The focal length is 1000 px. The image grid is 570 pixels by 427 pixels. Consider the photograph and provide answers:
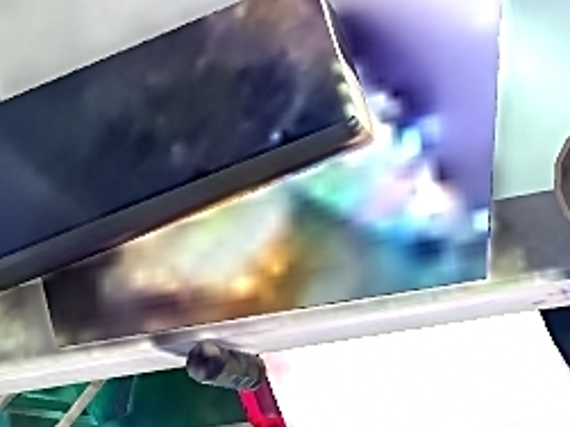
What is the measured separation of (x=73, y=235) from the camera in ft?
1.339

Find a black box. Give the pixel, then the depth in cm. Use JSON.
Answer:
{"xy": [21, 198], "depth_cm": 41.4}

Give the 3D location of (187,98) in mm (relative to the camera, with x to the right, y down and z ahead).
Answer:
(-38, -45, 399)

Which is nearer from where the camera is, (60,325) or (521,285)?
(521,285)

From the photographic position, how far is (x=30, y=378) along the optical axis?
0.466m

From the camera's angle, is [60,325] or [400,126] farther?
[60,325]

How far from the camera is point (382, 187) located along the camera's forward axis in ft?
1.305

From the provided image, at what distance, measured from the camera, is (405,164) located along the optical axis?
39.7cm

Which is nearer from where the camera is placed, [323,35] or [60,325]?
[323,35]

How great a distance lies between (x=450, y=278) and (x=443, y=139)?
0.184 ft

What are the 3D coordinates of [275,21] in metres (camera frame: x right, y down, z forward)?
(-0.004, -0.076, 0.395)

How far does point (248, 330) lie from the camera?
409 mm

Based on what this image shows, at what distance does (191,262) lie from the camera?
419mm

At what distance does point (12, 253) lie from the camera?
41.0 cm

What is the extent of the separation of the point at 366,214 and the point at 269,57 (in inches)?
2.86

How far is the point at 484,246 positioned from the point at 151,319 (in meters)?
0.139

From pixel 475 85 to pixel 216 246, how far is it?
4.89 inches

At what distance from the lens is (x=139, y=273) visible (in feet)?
1.397
